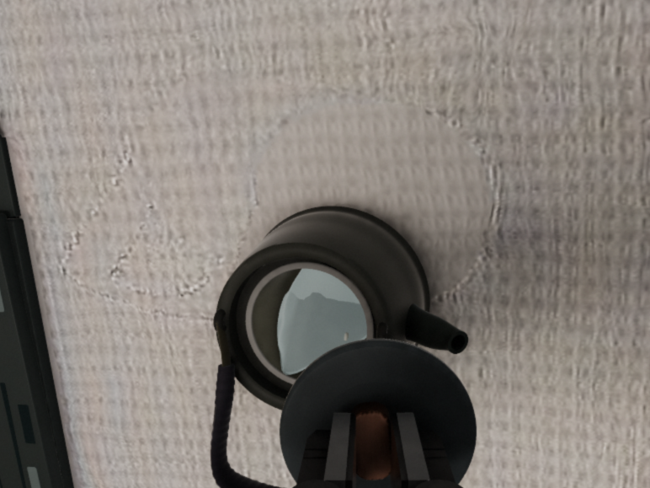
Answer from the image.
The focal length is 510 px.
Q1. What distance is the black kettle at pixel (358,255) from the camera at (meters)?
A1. 0.220 meters

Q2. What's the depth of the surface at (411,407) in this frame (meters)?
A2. 0.151 meters

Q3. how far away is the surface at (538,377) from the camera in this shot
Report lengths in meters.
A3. 0.256 meters

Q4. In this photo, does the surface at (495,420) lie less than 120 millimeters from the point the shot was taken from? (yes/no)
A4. no

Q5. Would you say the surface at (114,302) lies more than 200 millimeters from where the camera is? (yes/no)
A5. yes

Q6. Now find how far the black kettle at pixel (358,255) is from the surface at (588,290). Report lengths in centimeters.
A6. 11.8 centimeters

